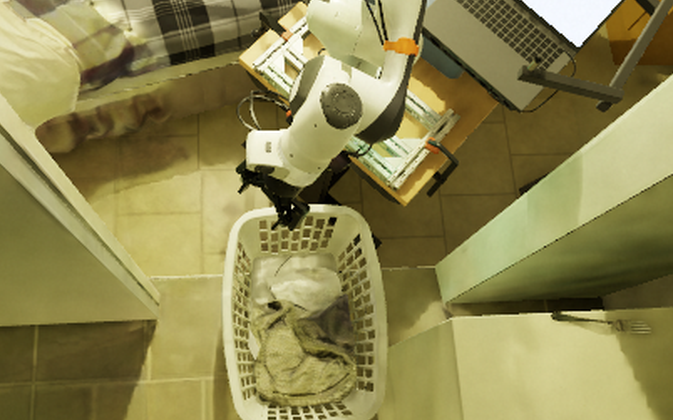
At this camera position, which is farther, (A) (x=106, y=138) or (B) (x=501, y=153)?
(B) (x=501, y=153)

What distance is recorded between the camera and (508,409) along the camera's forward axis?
1096 millimetres

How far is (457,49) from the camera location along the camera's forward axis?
1.491m

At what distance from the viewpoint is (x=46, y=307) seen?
5.051ft

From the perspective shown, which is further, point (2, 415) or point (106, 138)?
point (106, 138)

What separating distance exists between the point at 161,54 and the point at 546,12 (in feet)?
3.613

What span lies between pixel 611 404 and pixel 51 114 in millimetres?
1768

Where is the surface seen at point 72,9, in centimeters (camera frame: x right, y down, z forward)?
(-77.2, -58.8, 184.3)

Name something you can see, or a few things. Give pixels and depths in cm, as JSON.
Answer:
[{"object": "dark cloth", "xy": [327, 320], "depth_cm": 183.8}, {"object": "white cloth", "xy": [317, 288], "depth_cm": 188.8}, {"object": "white laundry basket", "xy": [256, 290], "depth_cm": 191.2}, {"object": "towel", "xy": [312, 368], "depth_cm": 177.7}]

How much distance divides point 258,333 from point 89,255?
2.590 feet

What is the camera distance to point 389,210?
8.087ft

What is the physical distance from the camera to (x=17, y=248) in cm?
101.7

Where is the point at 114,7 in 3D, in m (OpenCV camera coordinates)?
(-0.651, -0.594, 1.850)

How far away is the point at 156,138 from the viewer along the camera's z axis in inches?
95.91

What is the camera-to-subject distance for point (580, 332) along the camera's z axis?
115.5 cm

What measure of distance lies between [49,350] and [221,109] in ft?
3.748

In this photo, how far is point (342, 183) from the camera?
2475mm

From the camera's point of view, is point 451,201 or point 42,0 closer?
point 42,0
